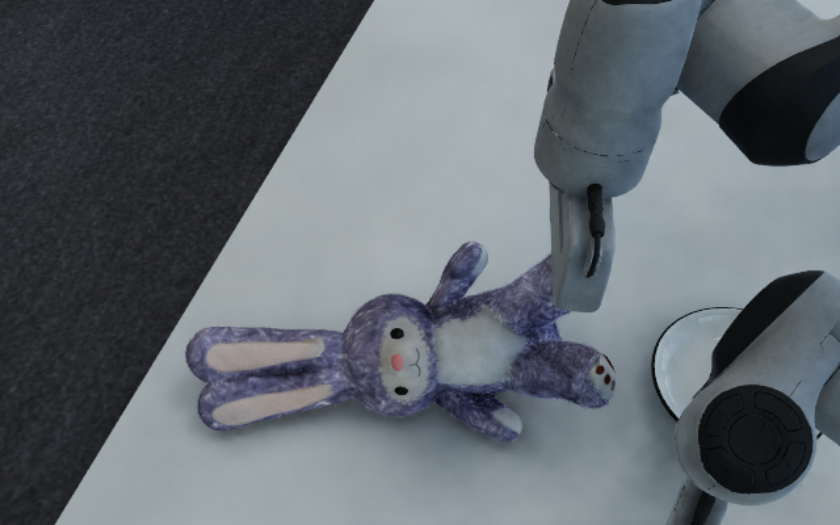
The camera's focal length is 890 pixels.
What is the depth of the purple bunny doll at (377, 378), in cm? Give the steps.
Physical size ~ 35.5 cm
Edges: (219, 430), (561, 318)
Size in pixels = sqrt((561 - 219)**2 + (430 - 318)**2) = 360 px
Distance = focal length * physical size / size in pixels = 890 * 35.5 / 360 = 87.8 cm
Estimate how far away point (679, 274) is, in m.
1.040
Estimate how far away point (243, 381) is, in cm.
88.5
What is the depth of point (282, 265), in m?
1.045
